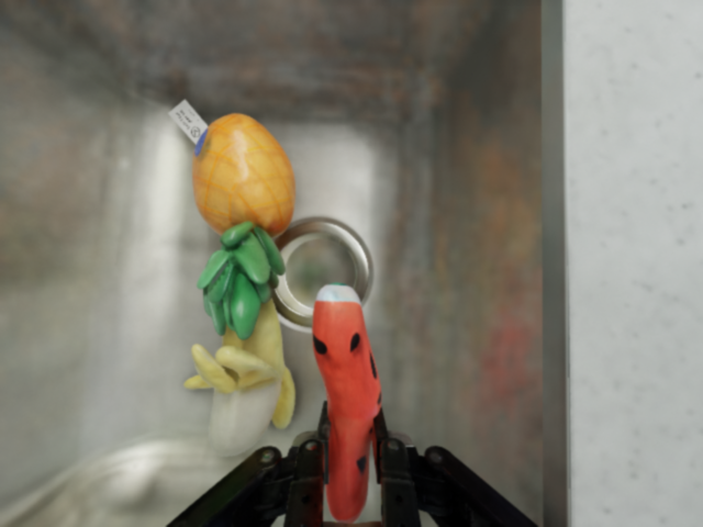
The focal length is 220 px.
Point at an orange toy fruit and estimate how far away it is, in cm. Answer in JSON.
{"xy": [252, 202], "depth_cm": 15.3}
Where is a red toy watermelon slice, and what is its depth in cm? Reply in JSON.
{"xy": [341, 349], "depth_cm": 11.8}
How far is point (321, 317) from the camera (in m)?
0.116
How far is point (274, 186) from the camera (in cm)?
16.3
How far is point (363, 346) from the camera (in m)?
0.128
